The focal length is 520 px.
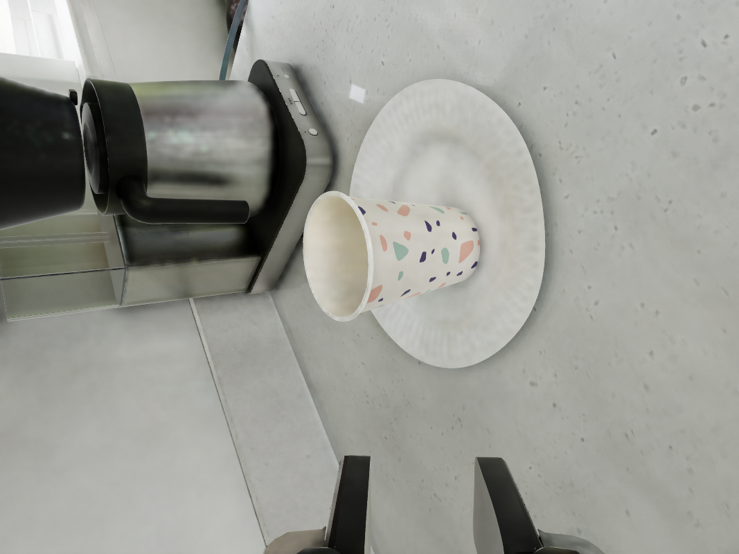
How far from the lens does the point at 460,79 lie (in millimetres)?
393

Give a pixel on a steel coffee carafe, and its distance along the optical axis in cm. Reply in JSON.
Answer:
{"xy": [207, 133], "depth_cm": 51.9}

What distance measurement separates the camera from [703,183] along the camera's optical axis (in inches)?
10.33

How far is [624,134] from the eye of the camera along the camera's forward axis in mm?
294

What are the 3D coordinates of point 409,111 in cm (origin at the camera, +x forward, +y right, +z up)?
(42.0, 3.2, 13.4)

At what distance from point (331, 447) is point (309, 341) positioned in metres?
0.130

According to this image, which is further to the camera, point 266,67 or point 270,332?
point 270,332

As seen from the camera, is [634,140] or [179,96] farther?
[179,96]

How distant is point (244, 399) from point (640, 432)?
0.446m

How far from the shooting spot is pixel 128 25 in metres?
1.011

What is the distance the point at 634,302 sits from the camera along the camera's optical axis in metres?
0.299

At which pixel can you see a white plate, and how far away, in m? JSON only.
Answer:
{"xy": [446, 131], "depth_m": 0.400}

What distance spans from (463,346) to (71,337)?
460 millimetres

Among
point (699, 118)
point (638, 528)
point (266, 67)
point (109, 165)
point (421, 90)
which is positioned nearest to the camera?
point (699, 118)

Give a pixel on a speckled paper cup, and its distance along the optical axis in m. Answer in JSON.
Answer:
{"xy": [406, 251], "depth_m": 0.340}

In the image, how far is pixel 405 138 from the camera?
437 mm

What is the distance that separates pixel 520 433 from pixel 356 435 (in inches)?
9.50

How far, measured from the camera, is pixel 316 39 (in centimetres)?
55.7

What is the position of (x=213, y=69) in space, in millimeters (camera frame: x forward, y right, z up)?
(1035, -306, 408)

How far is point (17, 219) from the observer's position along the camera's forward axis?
0.467 meters
